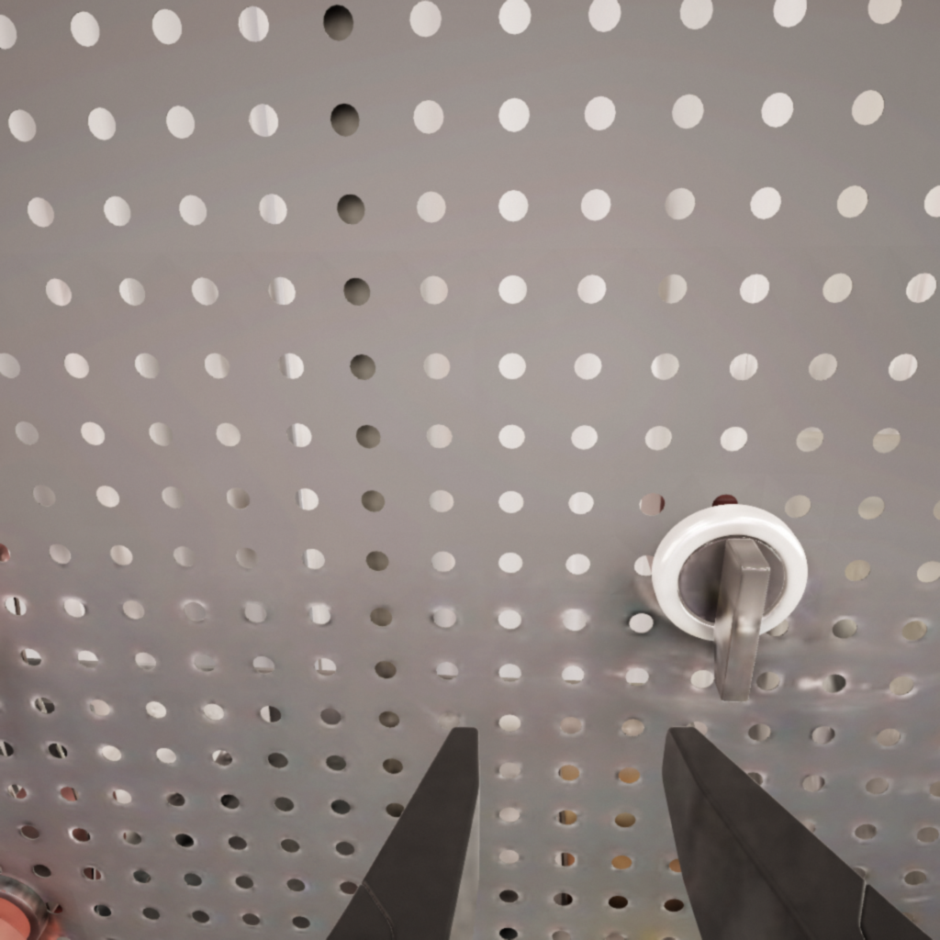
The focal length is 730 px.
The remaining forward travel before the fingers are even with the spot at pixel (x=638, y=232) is 2 inches.
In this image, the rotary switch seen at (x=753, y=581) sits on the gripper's right.
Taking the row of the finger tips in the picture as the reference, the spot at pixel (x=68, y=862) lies below it.
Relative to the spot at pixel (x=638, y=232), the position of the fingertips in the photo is lower.
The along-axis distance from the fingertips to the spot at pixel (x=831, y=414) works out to 2 inches.
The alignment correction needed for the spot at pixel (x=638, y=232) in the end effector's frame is 1 inch to the right and 3 inches up.
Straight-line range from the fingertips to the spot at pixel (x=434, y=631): 3 inches.
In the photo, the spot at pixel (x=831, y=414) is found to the right of the gripper.
